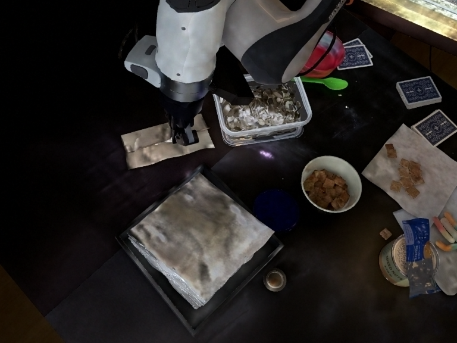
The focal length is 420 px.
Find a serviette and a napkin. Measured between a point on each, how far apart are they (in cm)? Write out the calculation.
Serviette: pixel (435, 172), depth ≈ 87.2 cm
Napkin: pixel (206, 242), depth ≈ 69.8 cm
Difference in the image plane ≈ 48.0 cm
Depth difference = 87.2 - 69.8 = 17.4 cm
Total distance = √(difference in the image plane² + depth difference²) = √(48.0² + 17.4²) = 51.1 cm
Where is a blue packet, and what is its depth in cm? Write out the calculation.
Location: (418, 242)
Opposite edges: (412, 219), (425, 294)
Apparent size = √((425 - 412)² + (294 - 219)²) = 76 px
Physical size ≈ 13.1 cm
Distance = focal length · physical size / apparent size = 420 · 13.1 / 76 = 72.4 cm
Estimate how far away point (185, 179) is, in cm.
78.5
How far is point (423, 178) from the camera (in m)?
0.865
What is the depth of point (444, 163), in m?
0.881
